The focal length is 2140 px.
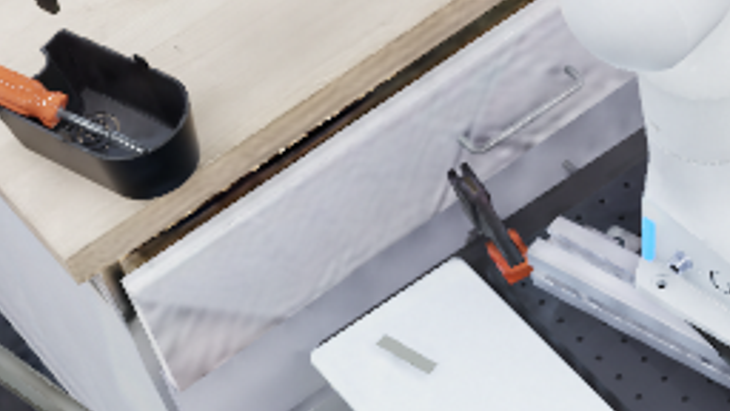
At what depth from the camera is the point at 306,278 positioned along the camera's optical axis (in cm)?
185.7

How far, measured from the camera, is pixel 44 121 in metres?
1.745

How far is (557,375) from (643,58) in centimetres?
39.1

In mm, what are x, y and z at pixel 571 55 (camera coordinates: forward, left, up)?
(1904, -183, 133)

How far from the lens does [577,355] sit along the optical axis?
5.541 feet

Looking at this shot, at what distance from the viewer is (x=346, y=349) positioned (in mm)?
1750

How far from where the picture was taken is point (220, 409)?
6.299 feet

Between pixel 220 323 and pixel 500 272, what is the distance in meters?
0.247

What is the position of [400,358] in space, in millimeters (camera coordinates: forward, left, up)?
(1732, -29, -124)

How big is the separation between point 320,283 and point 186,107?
24.4 centimetres

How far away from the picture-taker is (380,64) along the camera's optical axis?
1800 millimetres

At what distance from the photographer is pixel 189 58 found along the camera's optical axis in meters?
1.832

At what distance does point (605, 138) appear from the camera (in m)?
2.032
